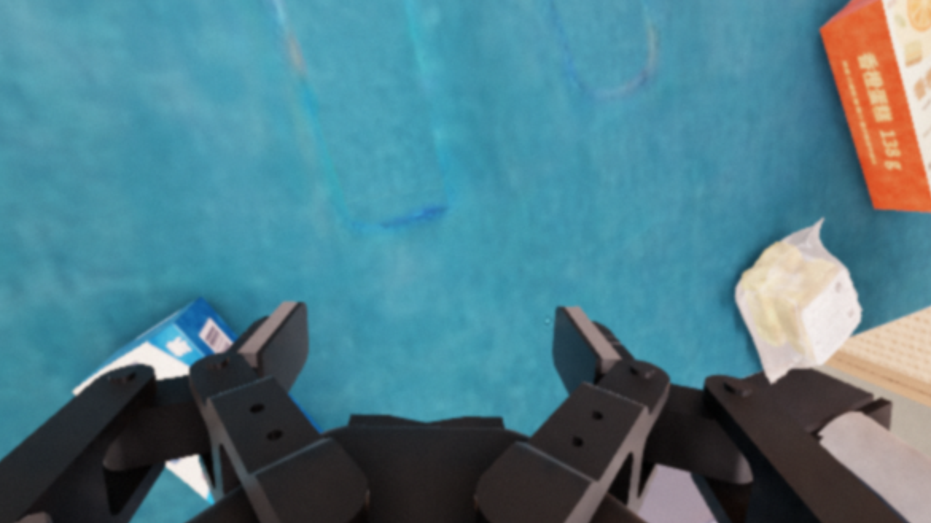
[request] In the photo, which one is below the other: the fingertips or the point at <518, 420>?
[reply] The point at <518, 420>.
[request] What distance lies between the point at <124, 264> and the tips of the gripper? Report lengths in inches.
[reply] 8.1 inches.
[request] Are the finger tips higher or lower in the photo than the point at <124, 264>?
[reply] Lower.
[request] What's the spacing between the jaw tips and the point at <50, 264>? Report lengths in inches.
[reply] 9.1 inches.
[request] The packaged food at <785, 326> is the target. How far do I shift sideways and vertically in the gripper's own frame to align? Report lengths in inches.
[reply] 12.4 inches right; 4.1 inches down.
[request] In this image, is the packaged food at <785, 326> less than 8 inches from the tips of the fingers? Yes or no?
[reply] No.
